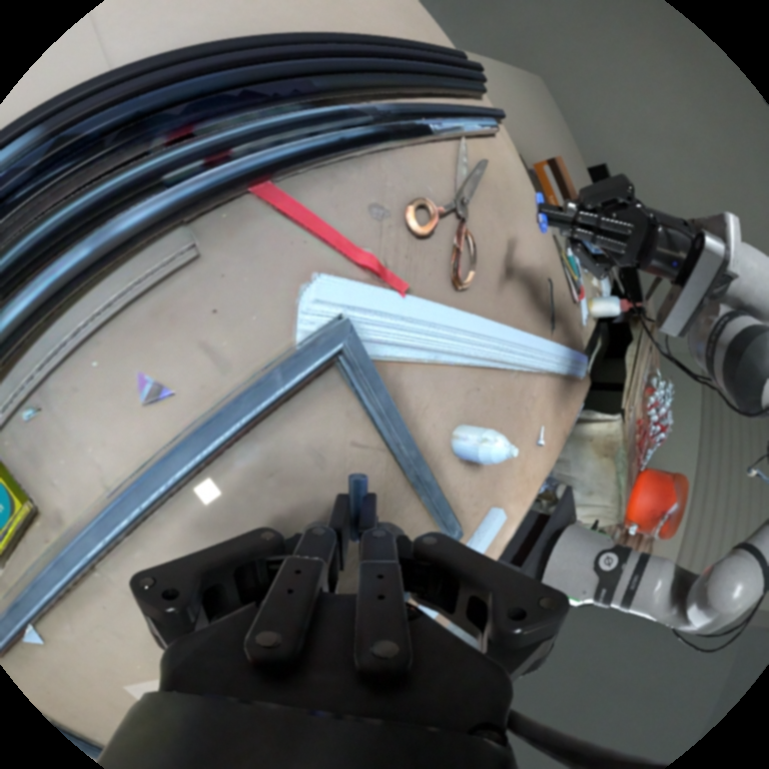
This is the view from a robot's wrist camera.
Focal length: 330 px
In the end effector's frame, what's the up/down move from the current aim to the black moulding located at (x=289, y=52) in cm? Positive means down.
-36.3
The black moulding located at (x=289, y=52), left or right of the fingertips, and how much in cm? Count right as positive.
-7.2
In this picture, how far from the camera is the scissors located at (x=467, y=184) in cm?
34.0
To get my fingers lined up with the red tape strip located at (x=286, y=205), which way and how far do I move sideways in cm? Use signs: + is right.
-6.2
By how much, and which way, is the scissors located at (x=467, y=184) off to the side of the gripper in cm? Positive means right.
+11.6
